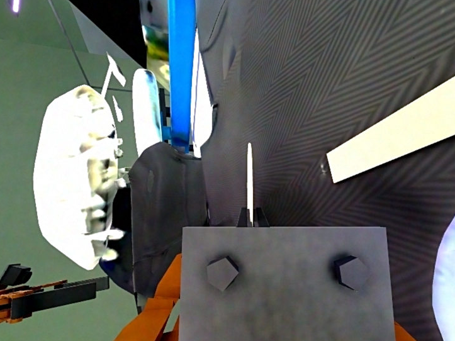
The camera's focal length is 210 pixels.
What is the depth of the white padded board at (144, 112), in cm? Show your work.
Physical size: about 8.3 cm
Endpoints: (133, 113), (159, 111)
Size in the image = sqrt((159 - 133)^2 + (113 - 111)^2) = 26 px
Distance from the camera = focal length * physical size / size in the image = 210 * 8.3 / 26 = 67.0 cm
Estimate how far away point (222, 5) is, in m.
0.383
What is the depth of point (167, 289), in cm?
7.1
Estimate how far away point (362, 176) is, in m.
0.144
